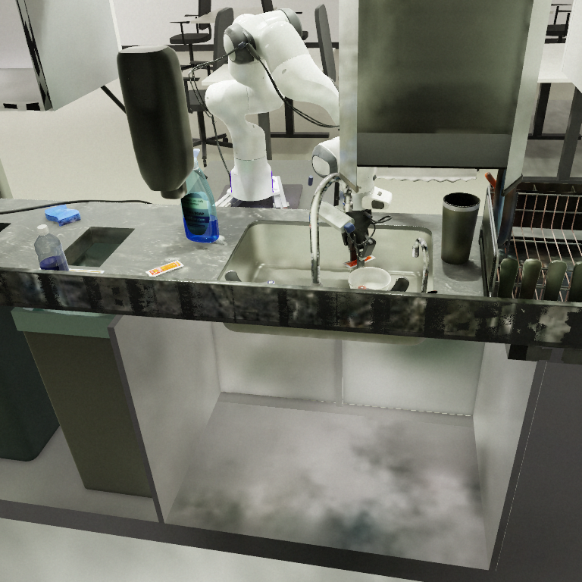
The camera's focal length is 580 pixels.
farther item, the dish rack at (555, 279) vs the blue dish soap bottle at (197, 213): The blue dish soap bottle
farther item, pixel (373, 395) vs the tap spout at (313, 232): Pixel (373, 395)
farther item, pixel (109, 342) vs pixel (264, 352): Pixel (264, 352)
